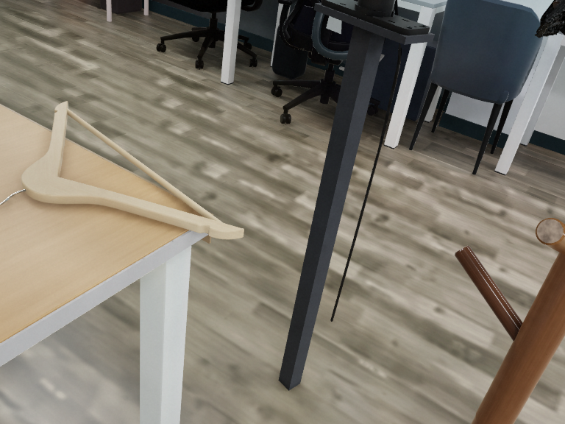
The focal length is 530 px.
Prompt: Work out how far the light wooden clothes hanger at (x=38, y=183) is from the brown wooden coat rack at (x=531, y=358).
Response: Estimated: 0.59m.

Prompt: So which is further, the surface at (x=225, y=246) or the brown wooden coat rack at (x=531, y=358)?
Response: The surface at (x=225, y=246) lies farther out.

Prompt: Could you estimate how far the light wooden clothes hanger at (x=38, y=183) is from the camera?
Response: That's 0.68m.

